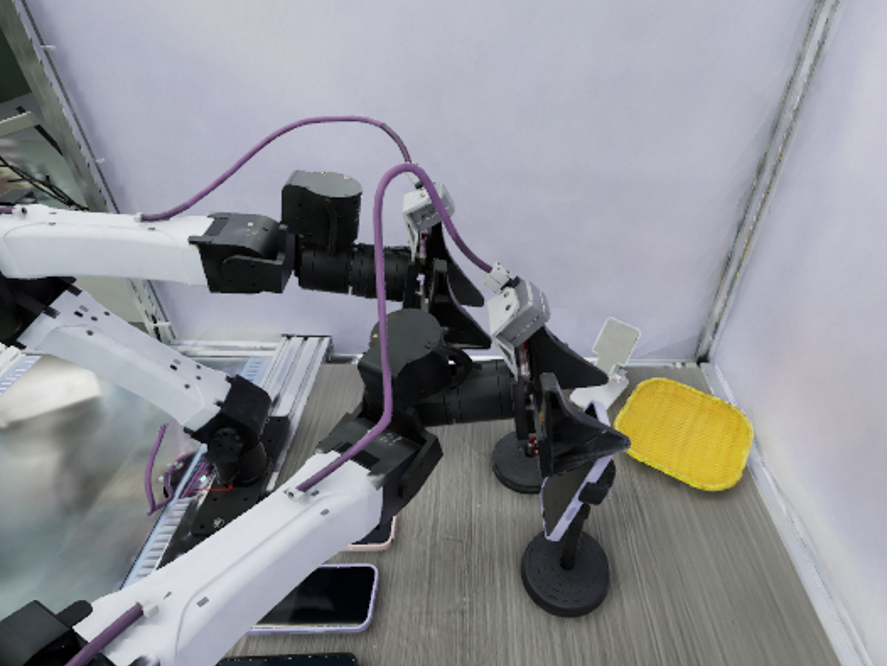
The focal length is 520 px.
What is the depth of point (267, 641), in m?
0.577
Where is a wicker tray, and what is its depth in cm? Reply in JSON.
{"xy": [698, 449], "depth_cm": 82.7}
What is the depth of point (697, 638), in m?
0.607
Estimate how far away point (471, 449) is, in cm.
80.3
